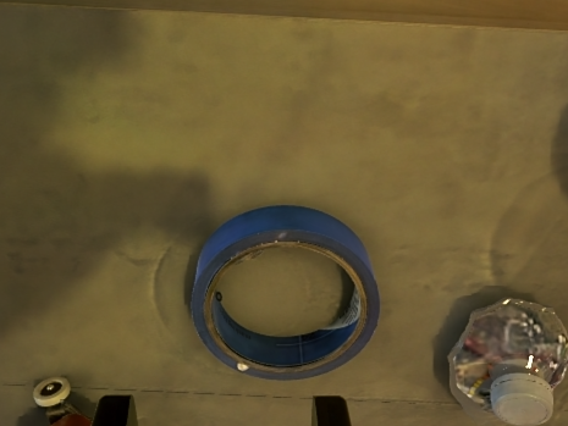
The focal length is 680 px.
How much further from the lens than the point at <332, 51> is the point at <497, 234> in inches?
About 1.9 inches
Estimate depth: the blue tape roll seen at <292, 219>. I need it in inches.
About 13.0 inches
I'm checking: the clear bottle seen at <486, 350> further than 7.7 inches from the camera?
Yes
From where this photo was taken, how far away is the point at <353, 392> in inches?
About 16.0 inches
